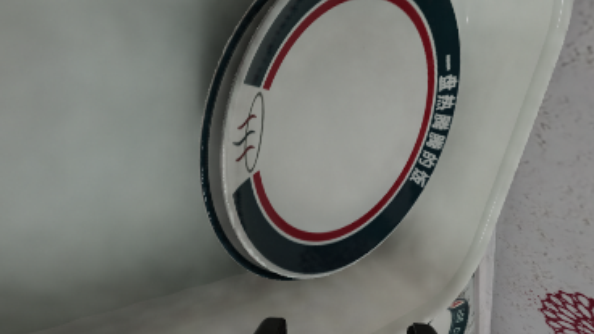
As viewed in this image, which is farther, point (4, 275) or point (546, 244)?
point (546, 244)

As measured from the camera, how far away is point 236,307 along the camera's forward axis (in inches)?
8.97

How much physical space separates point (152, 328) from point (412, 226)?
8.42 inches

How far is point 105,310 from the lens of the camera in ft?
0.617

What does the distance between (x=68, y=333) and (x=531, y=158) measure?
426 millimetres

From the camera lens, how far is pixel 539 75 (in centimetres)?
25.7

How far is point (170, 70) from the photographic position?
16.6 centimetres

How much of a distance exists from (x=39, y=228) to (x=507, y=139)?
0.910ft

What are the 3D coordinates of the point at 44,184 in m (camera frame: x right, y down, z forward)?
(-0.091, 0.007, 0.153)

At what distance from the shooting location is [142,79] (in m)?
0.161

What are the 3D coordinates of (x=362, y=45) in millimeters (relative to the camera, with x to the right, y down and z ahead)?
(35, -63, 205)

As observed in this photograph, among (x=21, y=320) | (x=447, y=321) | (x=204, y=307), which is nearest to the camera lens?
(x=21, y=320)

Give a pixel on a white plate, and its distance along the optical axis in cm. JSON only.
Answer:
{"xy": [301, 112], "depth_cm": 19.4}

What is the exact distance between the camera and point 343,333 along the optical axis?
0.762 feet

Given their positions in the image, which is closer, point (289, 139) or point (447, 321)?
point (289, 139)

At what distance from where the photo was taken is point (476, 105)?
28.7 cm

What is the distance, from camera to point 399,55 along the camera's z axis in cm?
22.7

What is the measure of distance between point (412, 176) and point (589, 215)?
10.44 inches
